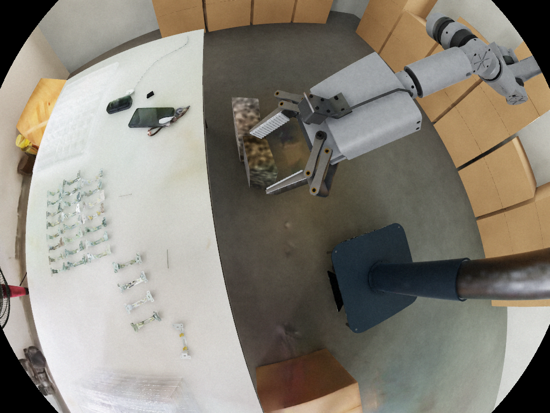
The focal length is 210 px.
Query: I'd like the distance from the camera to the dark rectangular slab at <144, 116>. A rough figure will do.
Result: 56 cm
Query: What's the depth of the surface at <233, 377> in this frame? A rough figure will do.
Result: 41 cm
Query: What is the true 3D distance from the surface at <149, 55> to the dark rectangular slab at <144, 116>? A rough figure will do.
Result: 46 cm
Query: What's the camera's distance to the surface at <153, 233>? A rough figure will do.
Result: 49 cm
